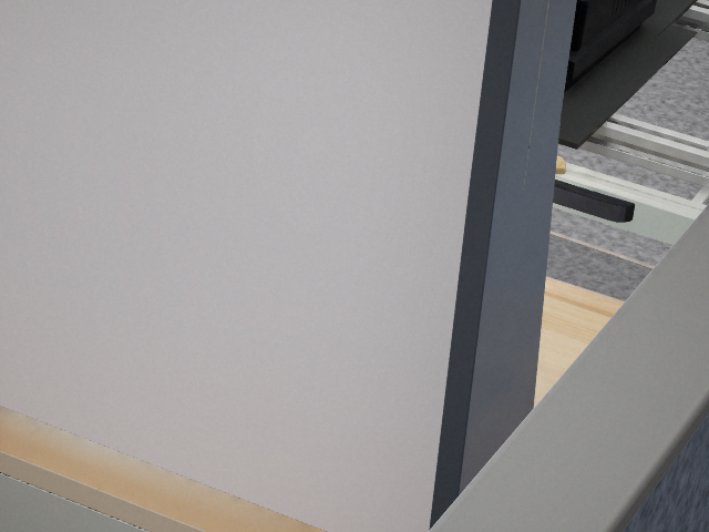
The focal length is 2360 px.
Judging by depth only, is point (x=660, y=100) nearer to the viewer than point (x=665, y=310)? no
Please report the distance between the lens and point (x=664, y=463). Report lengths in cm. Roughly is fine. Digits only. 69
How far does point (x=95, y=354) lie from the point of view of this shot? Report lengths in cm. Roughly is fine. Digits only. 105
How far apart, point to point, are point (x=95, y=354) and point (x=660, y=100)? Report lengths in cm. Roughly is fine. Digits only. 183
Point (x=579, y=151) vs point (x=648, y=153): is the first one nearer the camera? no
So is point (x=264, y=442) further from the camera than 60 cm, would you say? yes
